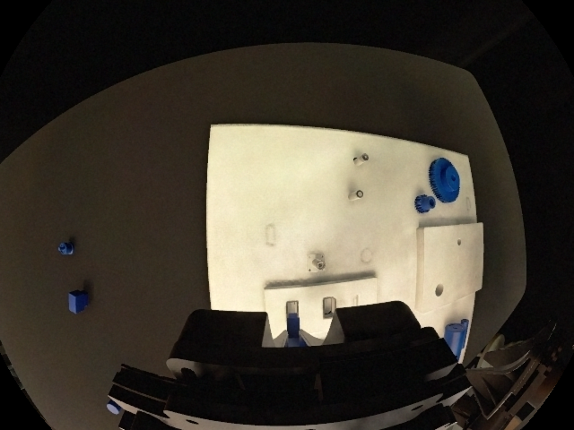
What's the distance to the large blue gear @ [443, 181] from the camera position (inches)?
Around 9.1 inches
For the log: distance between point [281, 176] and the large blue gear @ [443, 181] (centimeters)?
Around 21.0 centimeters
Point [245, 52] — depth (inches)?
Around 8.8 inches
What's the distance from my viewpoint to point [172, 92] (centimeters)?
Around 20.1 centimeters
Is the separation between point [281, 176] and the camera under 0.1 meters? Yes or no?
No
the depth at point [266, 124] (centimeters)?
Around 21.8 centimeters
